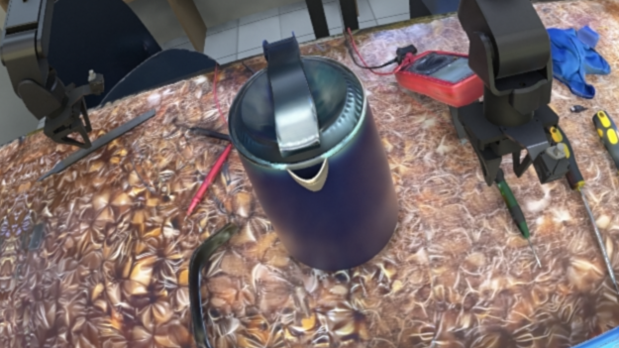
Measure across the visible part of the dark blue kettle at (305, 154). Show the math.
True size ≈ 12.2 cm
Edges: (246, 174), (378, 130)
Size in the image = √((378 - 246)² + (174 - 130)²) = 139 px
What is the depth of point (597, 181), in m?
0.440
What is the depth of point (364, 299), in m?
0.430
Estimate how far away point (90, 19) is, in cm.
133.0
